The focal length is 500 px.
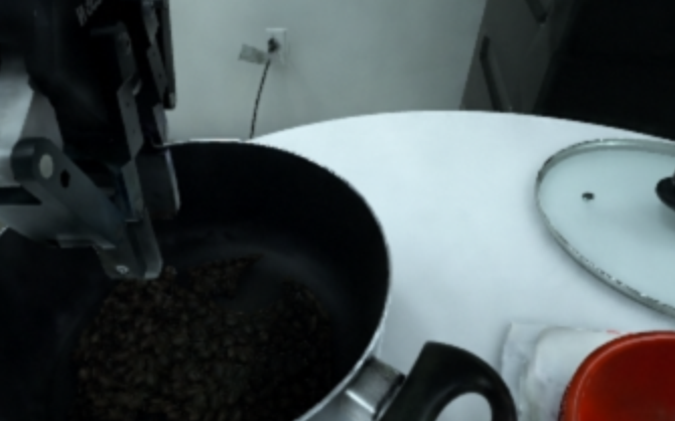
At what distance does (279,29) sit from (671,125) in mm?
973

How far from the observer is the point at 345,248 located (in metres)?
0.380

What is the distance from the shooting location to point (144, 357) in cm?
35.0

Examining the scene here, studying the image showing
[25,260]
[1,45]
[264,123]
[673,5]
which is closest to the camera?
[1,45]

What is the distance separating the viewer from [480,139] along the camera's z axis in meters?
0.584

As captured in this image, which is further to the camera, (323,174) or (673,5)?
(673,5)

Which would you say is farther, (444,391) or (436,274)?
(436,274)

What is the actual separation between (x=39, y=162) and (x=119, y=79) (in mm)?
42

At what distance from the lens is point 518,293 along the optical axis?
1.378 feet

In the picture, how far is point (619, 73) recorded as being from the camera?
2.279 ft

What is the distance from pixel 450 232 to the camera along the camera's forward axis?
1.538 feet

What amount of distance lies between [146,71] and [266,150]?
0.209 m

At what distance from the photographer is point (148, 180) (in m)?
0.214

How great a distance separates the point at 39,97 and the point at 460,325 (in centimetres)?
34.1

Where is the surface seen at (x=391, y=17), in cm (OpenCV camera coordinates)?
(14.0, -51.1, 132.8)

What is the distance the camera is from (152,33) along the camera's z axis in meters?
0.164

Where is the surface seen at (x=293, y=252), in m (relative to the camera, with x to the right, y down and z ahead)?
(-0.039, 0.035, 0.424)
